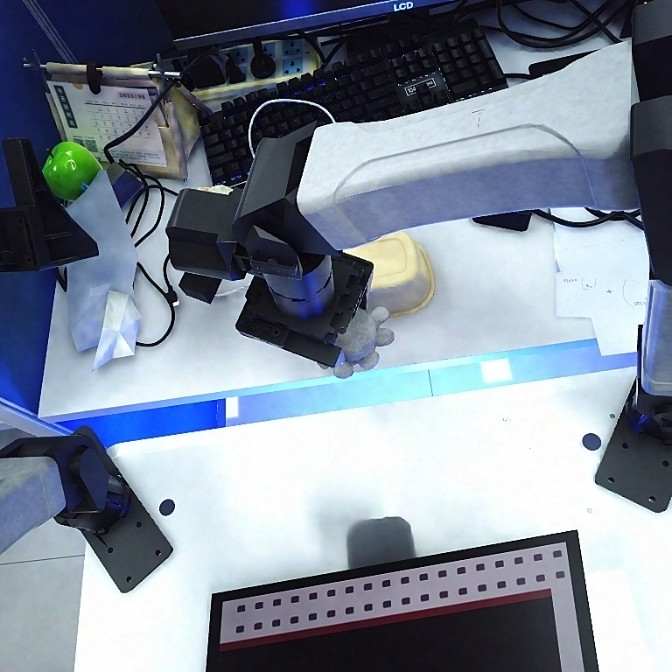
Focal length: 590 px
### distance from camera to the black cables at (x=170, y=296), in meters? Answer in JSON.
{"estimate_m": 0.778}

### What depth would a depth sensor at the camera report for the black cable at (x=594, y=222), in meters? Answer in JSON.
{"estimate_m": 0.717}

### Depth check: is the surface at (x=309, y=581) in front of the surface at (x=320, y=431) from the camera's point of view? Answer in JSON.
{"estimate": true}

### Tell me how far into the scene the surface at (x=606, y=304) sits, measured from the camera. In meters, please. Answer in JSON.
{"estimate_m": 0.683}

### How far is it from the surface at (x=351, y=497) over to the black cable at (x=594, y=222), in meters? Answer in JSON.
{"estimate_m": 0.439}

### Determine whether the surface at (x=1, y=28) is positioned farther from the camera than the surface at (x=351, y=497). Answer in JSON.
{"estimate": true}

### Which is nearer to the camera, would you say: the surface at (x=19, y=121) or the surface at (x=341, y=150)? Answer in JSON.
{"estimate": "surface at (x=341, y=150)"}

